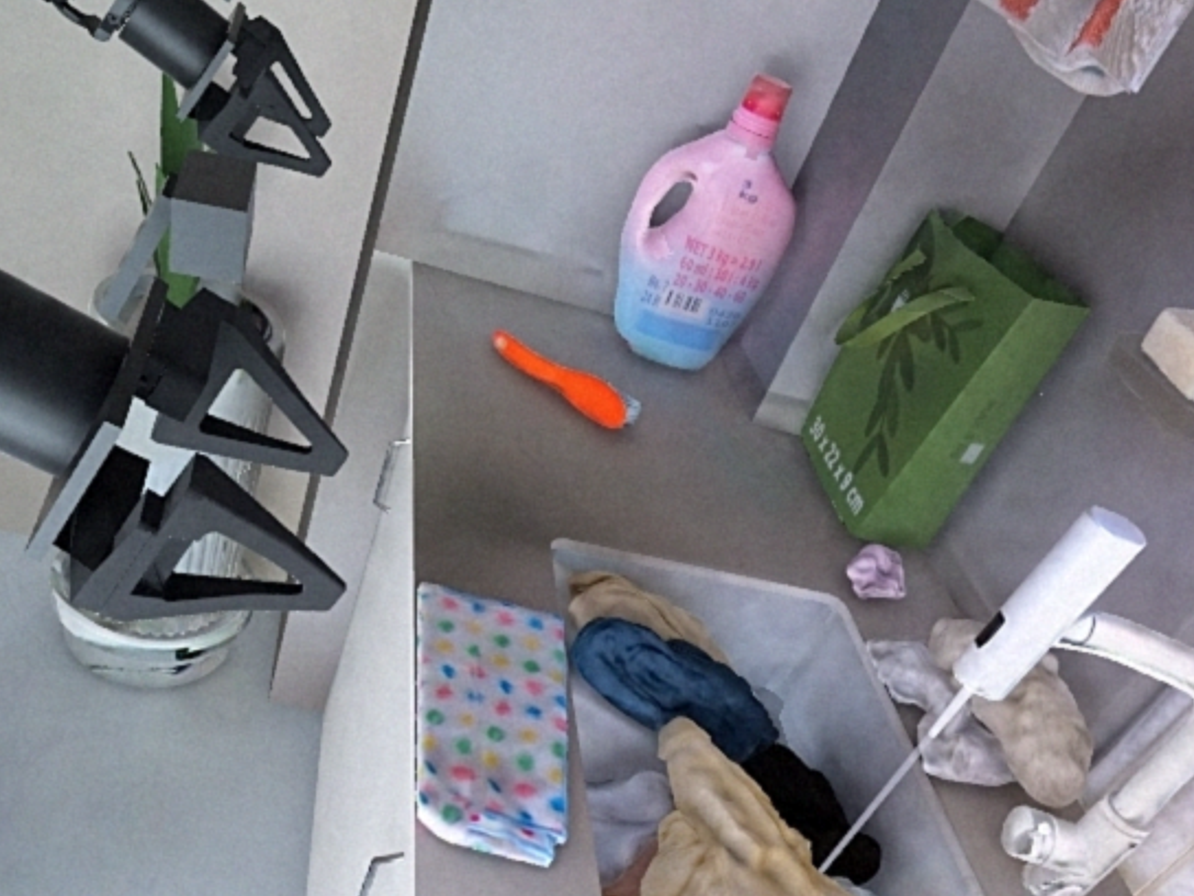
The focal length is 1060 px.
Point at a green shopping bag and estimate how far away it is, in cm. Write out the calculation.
Pixel: (905, 466)
Edges: (834, 506), (1018, 244)
Apparent size = sqrt((1018 - 834)**2 + (506 - 244)**2) = 320 px
Physical size ~ 34.2 cm
Depth = focal length * physical size / apparent size = 1060 * 34.2 / 320 = 113.3 cm
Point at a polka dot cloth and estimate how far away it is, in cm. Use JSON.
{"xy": [481, 796], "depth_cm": 70.4}
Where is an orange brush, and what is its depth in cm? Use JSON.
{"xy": [600, 402], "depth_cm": 115.1}
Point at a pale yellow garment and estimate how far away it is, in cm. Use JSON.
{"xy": [725, 870], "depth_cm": 78.3}
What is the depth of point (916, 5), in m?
1.113
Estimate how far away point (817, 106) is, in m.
1.263
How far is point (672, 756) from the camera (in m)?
0.883
